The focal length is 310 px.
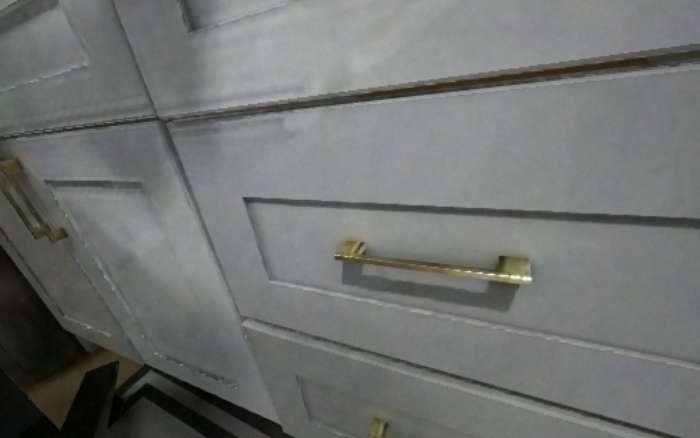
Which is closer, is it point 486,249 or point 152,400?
point 486,249

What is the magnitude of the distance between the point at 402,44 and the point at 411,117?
0.043 meters

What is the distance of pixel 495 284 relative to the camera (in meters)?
0.251

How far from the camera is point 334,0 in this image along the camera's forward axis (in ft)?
0.652

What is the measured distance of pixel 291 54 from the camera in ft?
0.734

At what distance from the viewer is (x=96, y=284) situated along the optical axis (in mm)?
599

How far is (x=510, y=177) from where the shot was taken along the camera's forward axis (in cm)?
20.8

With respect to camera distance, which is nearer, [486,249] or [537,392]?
[486,249]

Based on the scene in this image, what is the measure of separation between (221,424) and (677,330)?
32.79 inches

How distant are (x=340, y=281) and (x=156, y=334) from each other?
1.717 feet

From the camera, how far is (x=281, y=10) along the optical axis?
213mm

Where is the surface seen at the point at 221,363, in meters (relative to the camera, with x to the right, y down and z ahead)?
(-0.241, 0.272, 0.547)

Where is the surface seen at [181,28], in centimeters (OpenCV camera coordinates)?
(-13.6, -15.1, 24.8)

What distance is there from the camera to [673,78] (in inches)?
6.32

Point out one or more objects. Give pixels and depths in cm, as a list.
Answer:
- cabinet door (129,255): 49.2 cm

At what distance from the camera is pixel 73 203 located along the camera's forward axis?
48.6cm

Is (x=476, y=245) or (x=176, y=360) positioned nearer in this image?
(x=476, y=245)

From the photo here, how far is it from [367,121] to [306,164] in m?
0.068
